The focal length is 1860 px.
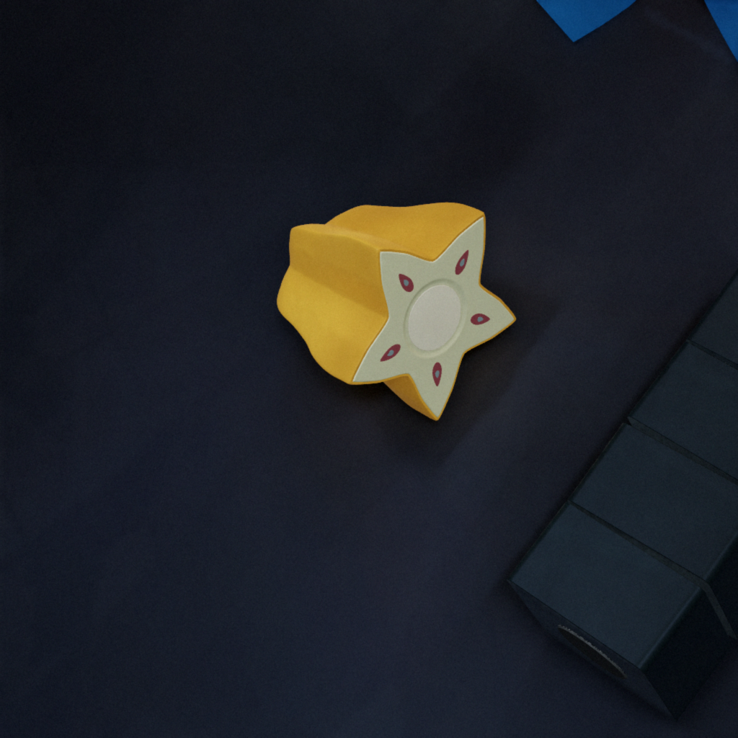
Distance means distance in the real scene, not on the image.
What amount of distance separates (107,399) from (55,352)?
0.080 feet

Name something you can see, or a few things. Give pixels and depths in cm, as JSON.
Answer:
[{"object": "yellow starfruit", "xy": [374, 304], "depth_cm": 43.1}]

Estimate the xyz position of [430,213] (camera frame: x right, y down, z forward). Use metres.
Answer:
(0.015, -0.037, 0.445)

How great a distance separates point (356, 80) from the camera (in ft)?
1.69

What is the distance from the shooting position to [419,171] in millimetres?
493

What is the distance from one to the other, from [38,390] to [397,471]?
110 mm

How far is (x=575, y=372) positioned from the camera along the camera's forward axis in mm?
450

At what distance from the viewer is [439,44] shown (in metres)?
0.51

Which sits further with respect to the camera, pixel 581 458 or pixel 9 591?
pixel 9 591

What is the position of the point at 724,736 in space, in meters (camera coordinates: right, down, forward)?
(0.076, 0.079, 0.397)

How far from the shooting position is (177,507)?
47.1 cm

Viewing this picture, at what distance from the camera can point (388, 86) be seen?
510mm

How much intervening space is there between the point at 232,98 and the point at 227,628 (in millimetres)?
159

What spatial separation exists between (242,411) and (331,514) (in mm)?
41

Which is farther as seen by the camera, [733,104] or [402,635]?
[733,104]

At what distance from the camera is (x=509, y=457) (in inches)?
17.53

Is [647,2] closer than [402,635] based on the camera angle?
No

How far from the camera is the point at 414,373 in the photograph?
441mm
